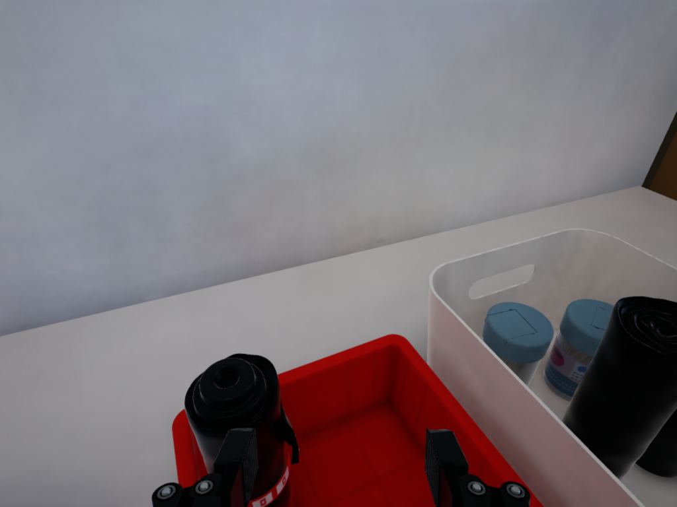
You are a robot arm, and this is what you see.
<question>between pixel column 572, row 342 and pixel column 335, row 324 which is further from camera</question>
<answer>pixel column 335, row 324</answer>
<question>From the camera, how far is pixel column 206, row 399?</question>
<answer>about 162 millimeters</answer>
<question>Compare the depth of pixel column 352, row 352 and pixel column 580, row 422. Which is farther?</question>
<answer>pixel column 352, row 352</answer>
